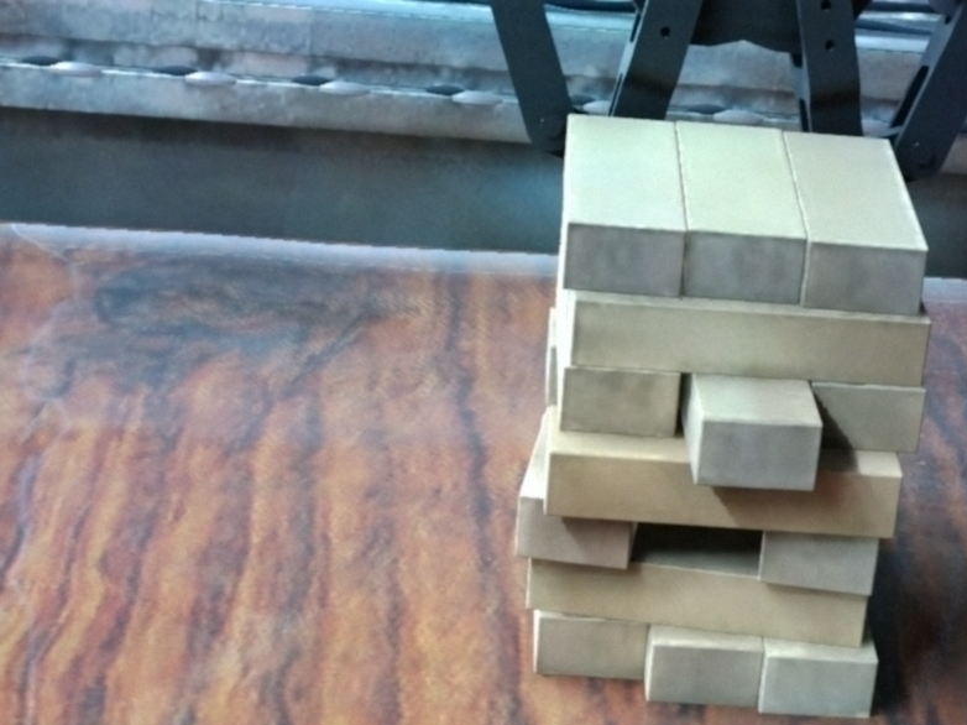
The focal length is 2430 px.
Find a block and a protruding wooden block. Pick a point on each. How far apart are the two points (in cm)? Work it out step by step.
Block: pixel (616, 324), depth ≈ 50.2 cm
Protruding wooden block: pixel (722, 433), depth ≈ 49.0 cm
Difference across the image ≈ 3.2 cm
Depth difference = 50.2 - 49.0 = 1.2 cm
Distance = sqrt(difference across the image^2 + depth difference^2) = sqrt(3.2^2 + 1.2^2) = 3.4 cm
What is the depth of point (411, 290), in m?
0.727
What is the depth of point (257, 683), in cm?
52.9
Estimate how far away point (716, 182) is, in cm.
52.5
